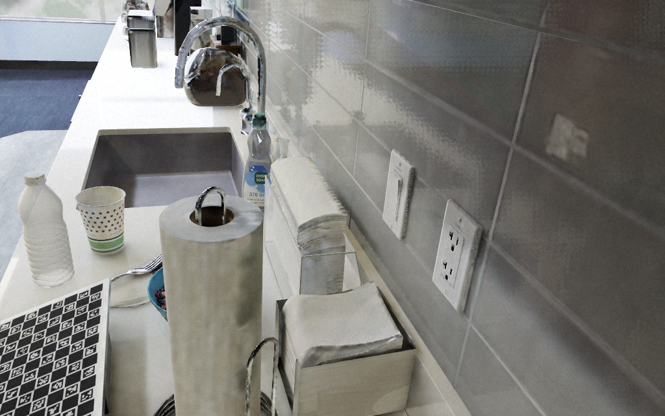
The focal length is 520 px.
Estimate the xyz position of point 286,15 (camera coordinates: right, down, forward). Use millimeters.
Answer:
(-117, -491, 1323)

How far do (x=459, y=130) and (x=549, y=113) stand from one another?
143 millimetres

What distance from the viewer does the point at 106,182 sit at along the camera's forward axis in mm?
1677

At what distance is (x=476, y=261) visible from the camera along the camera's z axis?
55.6cm

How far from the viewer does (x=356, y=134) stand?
88.8 centimetres

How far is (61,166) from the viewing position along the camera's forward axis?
4.458 feet

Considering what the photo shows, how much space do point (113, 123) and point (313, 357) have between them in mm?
1343

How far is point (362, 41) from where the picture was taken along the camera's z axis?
0.830 m

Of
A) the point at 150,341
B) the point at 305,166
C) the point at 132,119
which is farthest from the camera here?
the point at 132,119

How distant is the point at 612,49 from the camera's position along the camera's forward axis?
368mm

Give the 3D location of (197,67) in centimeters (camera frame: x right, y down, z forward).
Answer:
(-48.0, -49.9, 183.9)

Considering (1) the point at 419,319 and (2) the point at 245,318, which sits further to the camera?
(1) the point at 419,319

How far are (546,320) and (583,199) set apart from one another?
117 mm

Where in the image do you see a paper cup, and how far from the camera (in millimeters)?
(102, 223), 964 millimeters

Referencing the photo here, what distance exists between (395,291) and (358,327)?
0.350 feet

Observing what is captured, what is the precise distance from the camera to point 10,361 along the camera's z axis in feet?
2.325

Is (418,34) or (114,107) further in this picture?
(114,107)

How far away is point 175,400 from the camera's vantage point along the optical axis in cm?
57.8

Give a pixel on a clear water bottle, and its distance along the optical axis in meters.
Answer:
(36, 205), 0.829 meters
